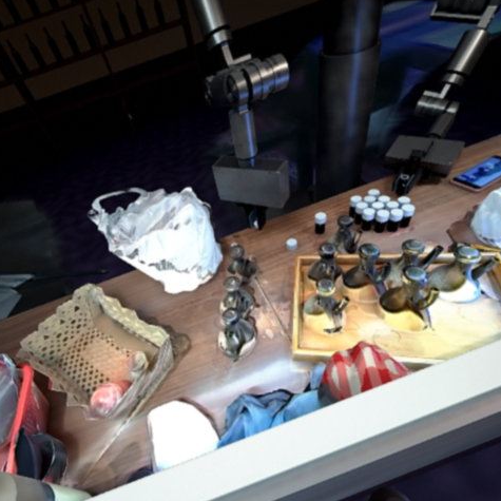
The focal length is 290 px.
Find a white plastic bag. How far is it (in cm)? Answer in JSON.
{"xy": [186, 229], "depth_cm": 63.2}
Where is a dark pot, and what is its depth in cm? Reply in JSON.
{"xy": [368, 277], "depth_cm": 57.4}
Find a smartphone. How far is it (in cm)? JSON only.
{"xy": [486, 168], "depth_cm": 76.0}
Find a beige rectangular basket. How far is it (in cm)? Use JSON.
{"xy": [97, 326], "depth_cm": 72.0}
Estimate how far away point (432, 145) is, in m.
0.76
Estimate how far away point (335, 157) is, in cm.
95.5
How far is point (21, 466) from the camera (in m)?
0.47
